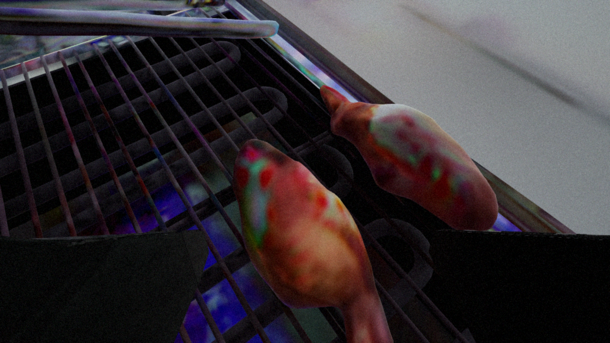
<question>What's the camera's distance to the surface at [187, 308]? Use a full sentence.</question>
<answer>In this image, the depth of the surface at [187, 308] is roughly 0.091 metres.</answer>
<question>distance from camera to the plump tapered food @ [281, 194]? Use a full sentence.</question>
<answer>By my estimate, the plump tapered food @ [281, 194] is 0.150 metres from the camera.</answer>
<question>what's the gap in depth from the surface at [271, 164] to the grill rack @ [204, 207]
Use a full sentence.</question>
<answer>Seen from the camera, the grill rack @ [204, 207] lies further off than the surface at [271, 164] by about 0.029 metres.</answer>
<question>The surface at [506, 216] and the surface at [121, 215]: which is further from the camera? Use a full sentence.</question>
<answer>Comparing the surface at [121, 215] and the surface at [506, 216], the more distant object is the surface at [121, 215].</answer>
